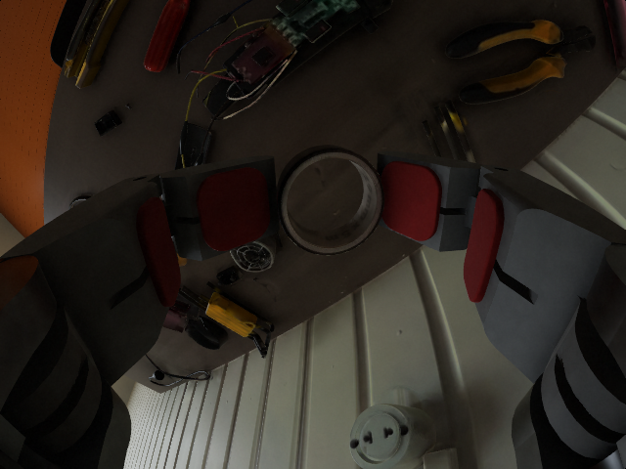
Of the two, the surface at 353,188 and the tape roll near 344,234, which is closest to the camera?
tape roll near 344,234
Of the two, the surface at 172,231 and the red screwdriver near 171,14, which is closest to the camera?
surface at 172,231
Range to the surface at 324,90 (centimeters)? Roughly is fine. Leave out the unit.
18
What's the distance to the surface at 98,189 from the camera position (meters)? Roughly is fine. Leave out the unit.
0.23
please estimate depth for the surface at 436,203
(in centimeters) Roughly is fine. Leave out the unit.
9
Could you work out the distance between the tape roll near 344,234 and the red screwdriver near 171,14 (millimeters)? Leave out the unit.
188
